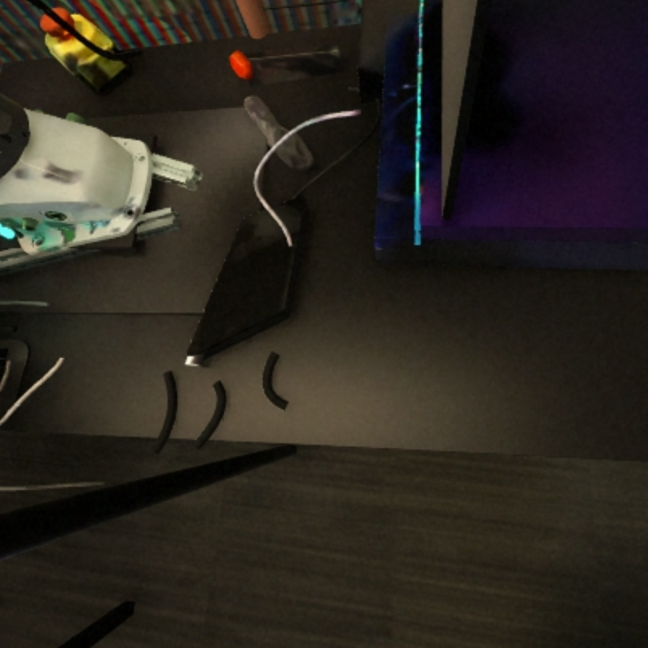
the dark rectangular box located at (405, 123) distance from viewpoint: 464 mm
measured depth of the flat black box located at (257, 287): 496 mm
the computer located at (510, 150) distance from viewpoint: 404 mm
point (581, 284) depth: 466 mm
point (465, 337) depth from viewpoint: 475 mm
